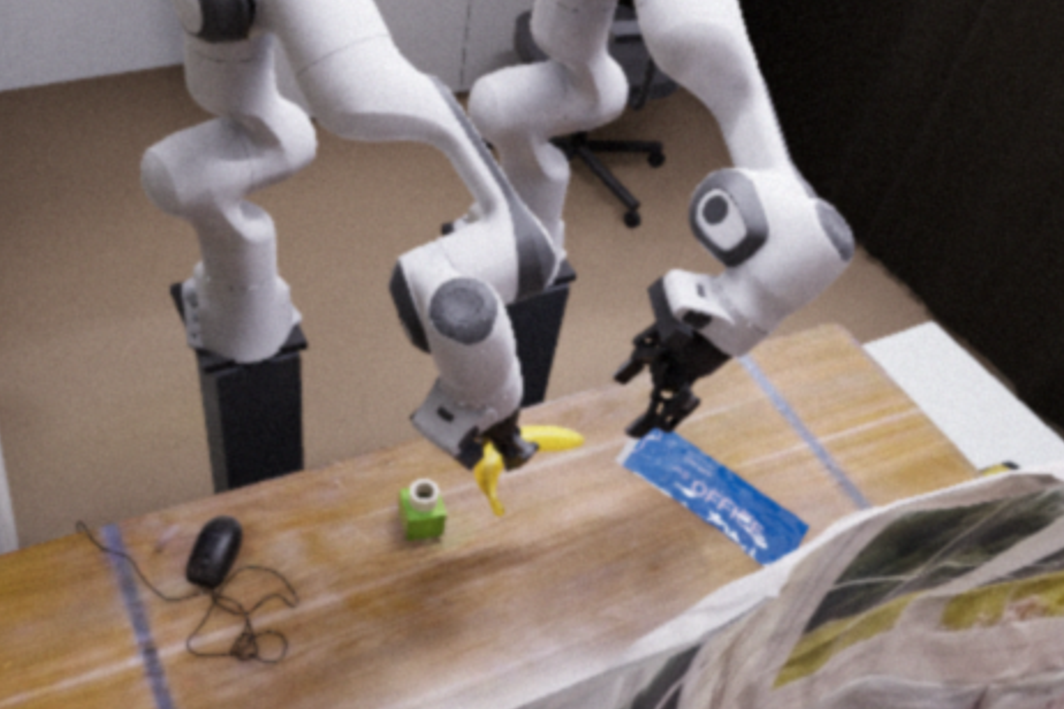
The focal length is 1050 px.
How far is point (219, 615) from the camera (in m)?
1.362
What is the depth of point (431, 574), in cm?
142.9
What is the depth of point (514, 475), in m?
1.554
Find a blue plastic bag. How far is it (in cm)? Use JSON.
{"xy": [705, 479], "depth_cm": 156.7}
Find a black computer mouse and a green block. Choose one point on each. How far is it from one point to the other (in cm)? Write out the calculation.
Black computer mouse: at (217, 558), depth: about 138.7 cm
Green block: at (420, 528), depth: about 144.3 cm
Difference in the image plane: about 26.9 cm
Depth difference = 144.3 - 138.7 = 5.6 cm
Straight-line distance = sqrt(difference in the image plane^2 + depth difference^2) = sqrt(26.9^2 + 5.6^2) = 27.5 cm
